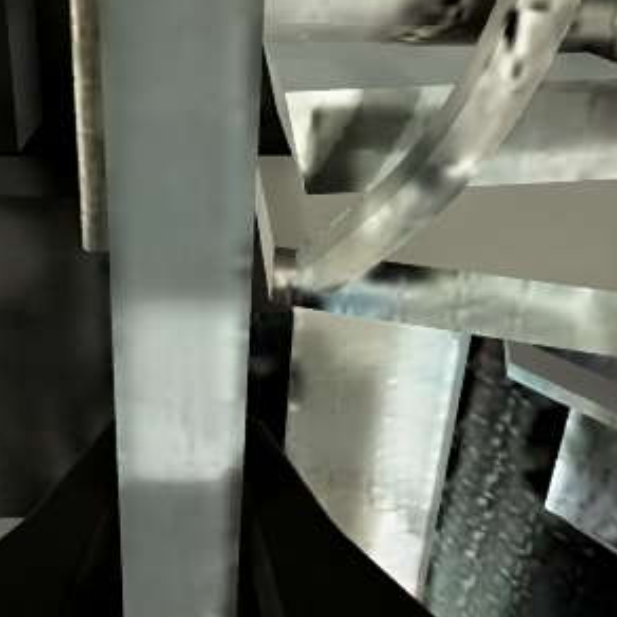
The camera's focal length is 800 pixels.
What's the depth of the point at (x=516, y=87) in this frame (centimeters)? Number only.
8.1
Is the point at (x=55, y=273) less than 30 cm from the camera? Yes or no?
Yes
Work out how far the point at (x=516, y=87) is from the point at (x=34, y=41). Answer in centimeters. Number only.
10.7
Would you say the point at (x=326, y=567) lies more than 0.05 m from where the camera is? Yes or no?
Yes
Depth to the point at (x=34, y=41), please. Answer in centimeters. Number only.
15.1
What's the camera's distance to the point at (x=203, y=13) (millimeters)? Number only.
64
